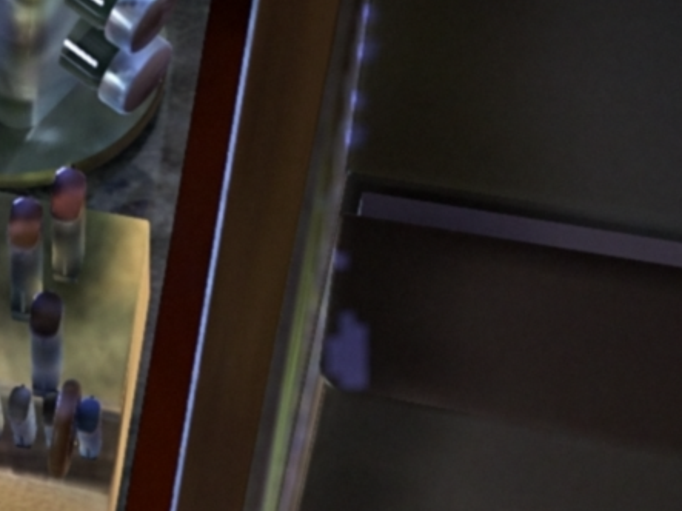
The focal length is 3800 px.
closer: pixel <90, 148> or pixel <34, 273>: Pixel <34, 273>
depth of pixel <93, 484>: 1.86 m
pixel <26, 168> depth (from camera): 2.07 m
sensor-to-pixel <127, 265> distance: 1.82 m
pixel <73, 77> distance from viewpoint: 2.09 m
